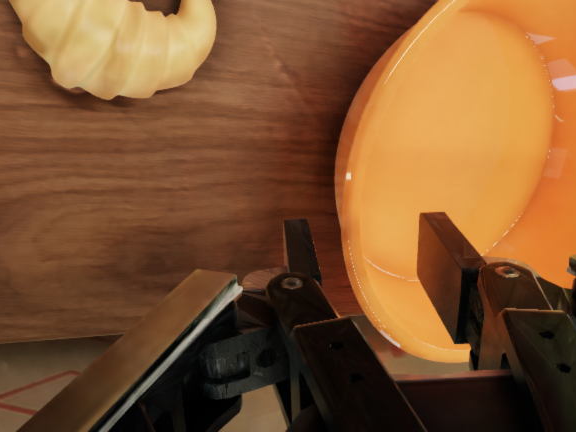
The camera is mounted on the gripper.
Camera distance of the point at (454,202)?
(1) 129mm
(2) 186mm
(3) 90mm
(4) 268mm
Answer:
4
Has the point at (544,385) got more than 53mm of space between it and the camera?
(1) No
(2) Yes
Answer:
2
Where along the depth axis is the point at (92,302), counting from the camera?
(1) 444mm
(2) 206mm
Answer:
2
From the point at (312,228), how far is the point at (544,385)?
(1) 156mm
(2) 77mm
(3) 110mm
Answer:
1
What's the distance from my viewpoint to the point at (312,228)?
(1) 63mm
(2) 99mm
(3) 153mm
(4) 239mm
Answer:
4
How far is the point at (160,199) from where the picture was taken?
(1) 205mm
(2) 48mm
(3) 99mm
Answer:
1
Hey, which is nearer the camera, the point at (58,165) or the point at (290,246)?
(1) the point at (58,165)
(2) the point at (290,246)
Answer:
2
